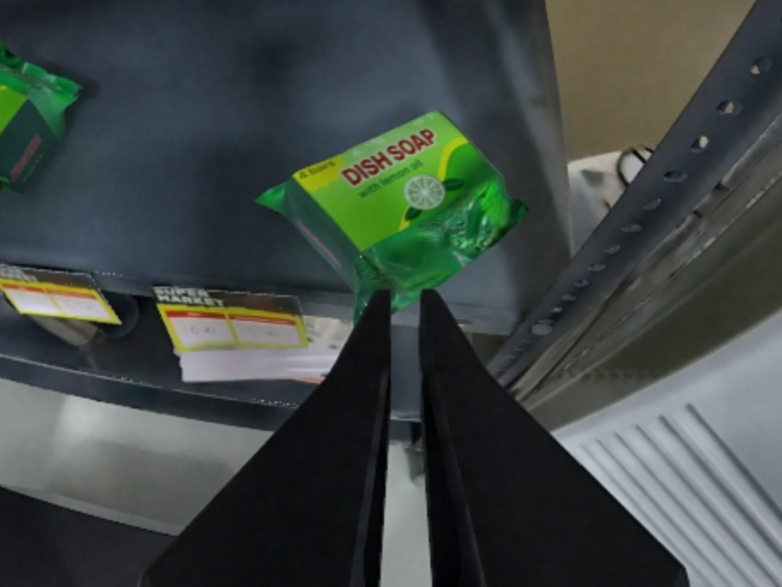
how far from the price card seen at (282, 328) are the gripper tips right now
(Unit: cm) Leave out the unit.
26.8
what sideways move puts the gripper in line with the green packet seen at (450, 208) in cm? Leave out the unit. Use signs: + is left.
-2.7
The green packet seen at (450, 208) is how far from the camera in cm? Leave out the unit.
29.0
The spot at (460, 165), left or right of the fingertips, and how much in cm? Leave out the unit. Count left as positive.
-3.4
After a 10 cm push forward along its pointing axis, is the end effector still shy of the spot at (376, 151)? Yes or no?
Yes
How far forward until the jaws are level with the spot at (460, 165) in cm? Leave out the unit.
18.8
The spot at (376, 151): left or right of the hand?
left
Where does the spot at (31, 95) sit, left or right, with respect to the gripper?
left
